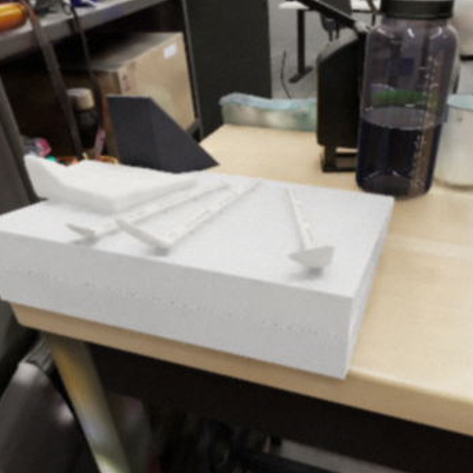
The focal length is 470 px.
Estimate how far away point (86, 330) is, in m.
0.40
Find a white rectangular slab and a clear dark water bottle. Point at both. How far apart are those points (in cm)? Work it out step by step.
White rectangular slab: pixel (72, 299), depth ≈ 36.7 cm
Clear dark water bottle: pixel (414, 135), depth ≈ 49.2 cm
Gap across the image ≈ 34.0 cm
Depth gap = 49.2 - 36.7 = 12.5 cm
Straight-line distance = sqrt(gap across the image^2 + depth gap^2) = sqrt(34.0^2 + 12.5^2) = 36.2 cm
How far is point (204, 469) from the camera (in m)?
1.08
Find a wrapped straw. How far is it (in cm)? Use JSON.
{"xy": [313, 258], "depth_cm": 30.4}
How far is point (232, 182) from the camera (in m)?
0.51
